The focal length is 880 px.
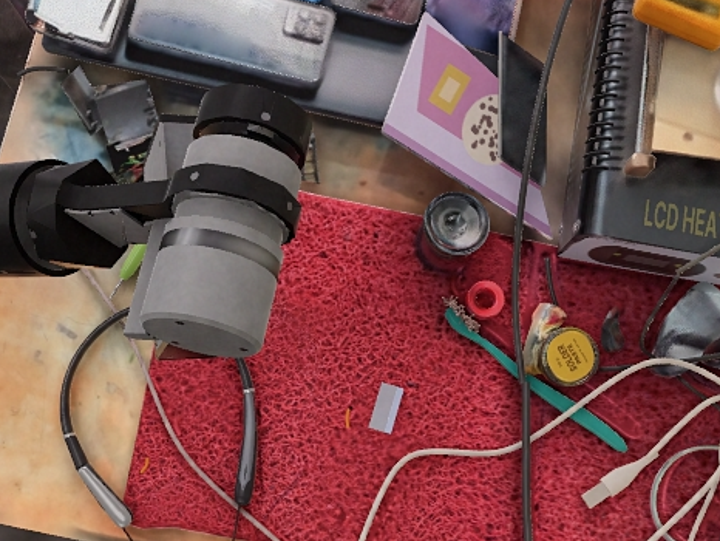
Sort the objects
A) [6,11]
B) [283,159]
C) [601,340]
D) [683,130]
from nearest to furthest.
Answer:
[283,159], [683,130], [601,340], [6,11]

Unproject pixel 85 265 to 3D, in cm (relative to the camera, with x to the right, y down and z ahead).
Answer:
(-13.9, -0.3, 44.7)

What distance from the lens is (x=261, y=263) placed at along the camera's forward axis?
385 millimetres

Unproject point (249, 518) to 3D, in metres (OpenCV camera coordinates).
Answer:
(-0.088, 0.197, 0.693)

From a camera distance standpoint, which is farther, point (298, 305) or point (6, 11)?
point (6, 11)

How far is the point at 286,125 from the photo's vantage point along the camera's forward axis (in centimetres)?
40.7

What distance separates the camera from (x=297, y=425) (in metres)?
0.716

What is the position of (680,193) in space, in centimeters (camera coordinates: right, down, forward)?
(25.7, -6.1, 70.2)

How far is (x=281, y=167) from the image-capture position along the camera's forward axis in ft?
1.315

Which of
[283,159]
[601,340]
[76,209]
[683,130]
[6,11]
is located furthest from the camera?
[6,11]

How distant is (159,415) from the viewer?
71.4 centimetres

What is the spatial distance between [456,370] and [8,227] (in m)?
0.402

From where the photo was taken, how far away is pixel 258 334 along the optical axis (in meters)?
0.382

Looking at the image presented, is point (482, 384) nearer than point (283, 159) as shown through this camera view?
No

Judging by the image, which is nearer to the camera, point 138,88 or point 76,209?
point 76,209

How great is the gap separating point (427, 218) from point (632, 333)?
202 mm

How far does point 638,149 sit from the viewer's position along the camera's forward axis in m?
0.688

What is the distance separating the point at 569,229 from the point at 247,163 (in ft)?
1.327

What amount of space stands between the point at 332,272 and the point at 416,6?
0.816 ft

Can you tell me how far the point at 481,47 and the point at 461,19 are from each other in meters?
0.032

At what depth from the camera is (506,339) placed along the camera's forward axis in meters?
0.740

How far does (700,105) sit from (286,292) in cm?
36.6

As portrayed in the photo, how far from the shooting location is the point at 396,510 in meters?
0.702
